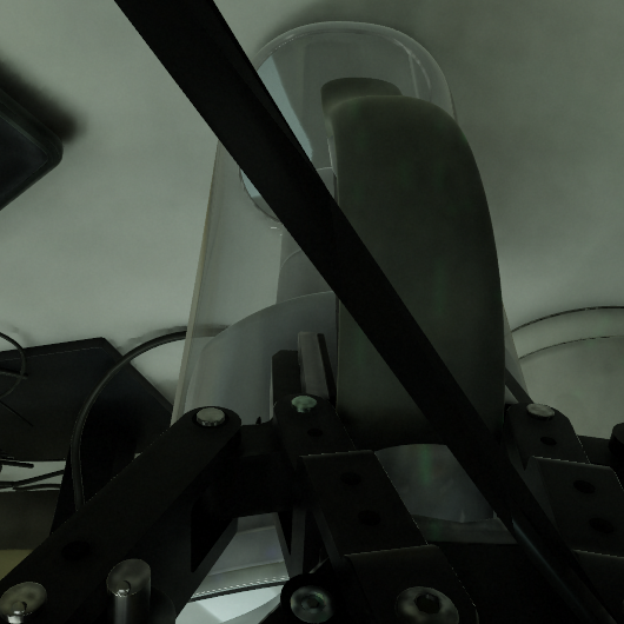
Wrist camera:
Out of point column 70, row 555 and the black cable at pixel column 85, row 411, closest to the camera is point column 70, row 555.
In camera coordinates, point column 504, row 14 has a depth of 29.5 cm.
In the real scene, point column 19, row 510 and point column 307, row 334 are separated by 91.3 cm, point to point.
